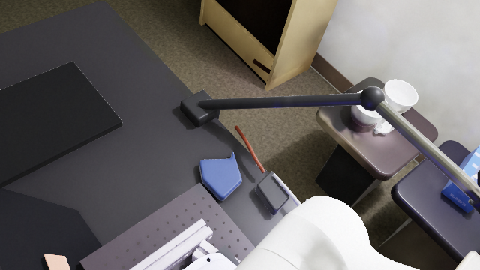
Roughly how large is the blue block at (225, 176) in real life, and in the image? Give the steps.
Physical size ≈ 9.3 cm
Edge pixels: (202, 182), (239, 173)
Size in pixels = √((239 - 202)² + (182 - 173)²) = 38 px
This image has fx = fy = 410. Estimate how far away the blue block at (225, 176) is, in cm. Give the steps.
Depth = focal length × physical size / size in pixels = 410 × 9.3 / 38 = 100.3 cm
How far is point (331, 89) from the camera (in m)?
2.271
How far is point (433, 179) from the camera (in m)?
1.458
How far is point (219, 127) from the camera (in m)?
1.081
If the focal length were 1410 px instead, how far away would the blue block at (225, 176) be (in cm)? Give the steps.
Depth = focal length × physical size / size in pixels = 1410 × 9.3 / 38 = 345.1 cm
